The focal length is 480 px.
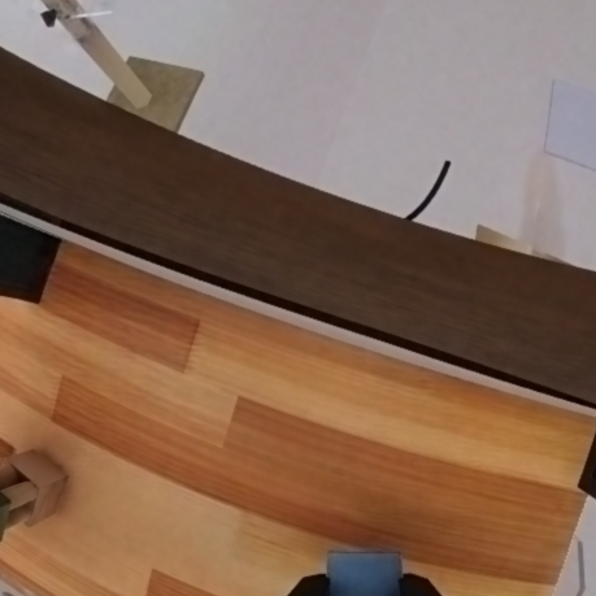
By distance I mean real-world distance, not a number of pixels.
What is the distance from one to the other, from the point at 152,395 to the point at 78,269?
0.085 m

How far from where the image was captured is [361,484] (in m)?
0.235

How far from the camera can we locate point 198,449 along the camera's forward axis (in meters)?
0.248

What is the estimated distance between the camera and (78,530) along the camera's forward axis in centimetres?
25.4

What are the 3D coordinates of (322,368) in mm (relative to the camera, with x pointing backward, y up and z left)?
(-242, -35, -12)

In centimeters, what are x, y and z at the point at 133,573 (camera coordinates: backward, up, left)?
(-24.8, -16.4, 10.3)

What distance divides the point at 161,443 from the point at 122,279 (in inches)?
3.61

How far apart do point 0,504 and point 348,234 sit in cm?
24.9

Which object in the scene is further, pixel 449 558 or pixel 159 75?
pixel 159 75

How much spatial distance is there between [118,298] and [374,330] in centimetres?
14.1

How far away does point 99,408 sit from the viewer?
10.13 inches

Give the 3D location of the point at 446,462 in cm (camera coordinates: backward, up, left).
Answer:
(-23.0, -8.6, -7.3)

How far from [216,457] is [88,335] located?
9.9 centimetres

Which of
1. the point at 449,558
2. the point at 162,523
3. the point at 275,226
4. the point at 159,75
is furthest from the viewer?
the point at 159,75

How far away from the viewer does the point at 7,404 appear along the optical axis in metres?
0.266

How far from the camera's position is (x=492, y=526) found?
0.224 m

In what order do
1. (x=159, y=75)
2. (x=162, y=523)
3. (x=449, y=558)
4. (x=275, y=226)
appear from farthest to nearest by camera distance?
(x=159, y=75), (x=162, y=523), (x=449, y=558), (x=275, y=226)

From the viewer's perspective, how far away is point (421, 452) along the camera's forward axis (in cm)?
23.3

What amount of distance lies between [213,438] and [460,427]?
0.419ft

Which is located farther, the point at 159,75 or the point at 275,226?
the point at 159,75

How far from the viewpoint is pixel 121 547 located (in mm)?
250

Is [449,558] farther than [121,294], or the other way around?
[121,294]

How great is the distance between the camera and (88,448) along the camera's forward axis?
257 millimetres
